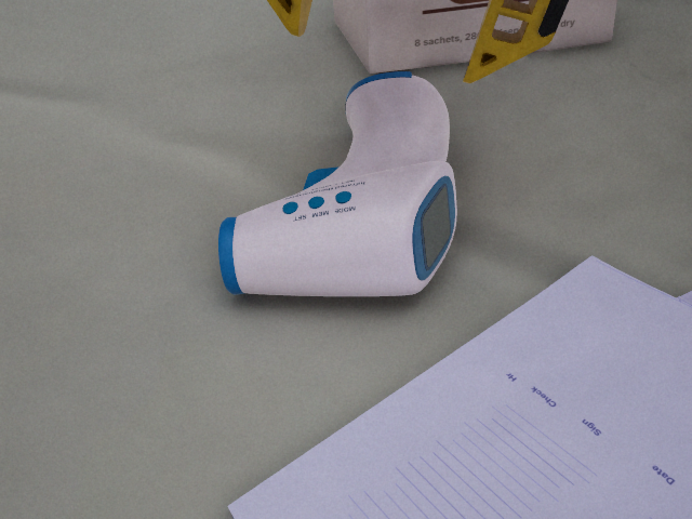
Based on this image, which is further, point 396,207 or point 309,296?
point 309,296

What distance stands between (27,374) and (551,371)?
0.573ft

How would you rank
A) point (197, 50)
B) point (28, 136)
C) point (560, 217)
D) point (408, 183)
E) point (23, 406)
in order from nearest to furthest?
point (23, 406)
point (408, 183)
point (560, 217)
point (28, 136)
point (197, 50)

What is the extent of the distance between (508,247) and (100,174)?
18.1cm

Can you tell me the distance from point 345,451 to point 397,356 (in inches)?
1.87

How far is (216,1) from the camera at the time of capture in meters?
0.578

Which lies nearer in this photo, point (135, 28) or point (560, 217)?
point (560, 217)

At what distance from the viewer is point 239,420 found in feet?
0.982

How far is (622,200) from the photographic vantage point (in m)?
0.394

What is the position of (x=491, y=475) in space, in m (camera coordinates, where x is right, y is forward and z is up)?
(0.043, 0.277, -0.063)

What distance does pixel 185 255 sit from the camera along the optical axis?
0.368m

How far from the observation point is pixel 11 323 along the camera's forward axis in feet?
1.107

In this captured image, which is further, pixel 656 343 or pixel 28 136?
pixel 28 136

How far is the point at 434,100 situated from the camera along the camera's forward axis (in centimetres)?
40.2

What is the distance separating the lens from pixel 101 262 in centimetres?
36.5

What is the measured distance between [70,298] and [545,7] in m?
0.201

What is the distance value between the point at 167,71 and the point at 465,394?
0.275 metres

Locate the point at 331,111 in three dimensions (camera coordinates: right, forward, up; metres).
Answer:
(-0.007, 0.458, 0.072)

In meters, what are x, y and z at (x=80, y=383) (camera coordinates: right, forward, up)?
(-0.088, 0.313, -0.041)

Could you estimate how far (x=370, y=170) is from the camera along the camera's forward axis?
0.353 meters

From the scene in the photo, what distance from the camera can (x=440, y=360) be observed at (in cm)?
32.0

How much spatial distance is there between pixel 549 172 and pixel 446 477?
179mm

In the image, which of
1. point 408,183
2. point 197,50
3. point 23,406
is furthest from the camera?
point 197,50
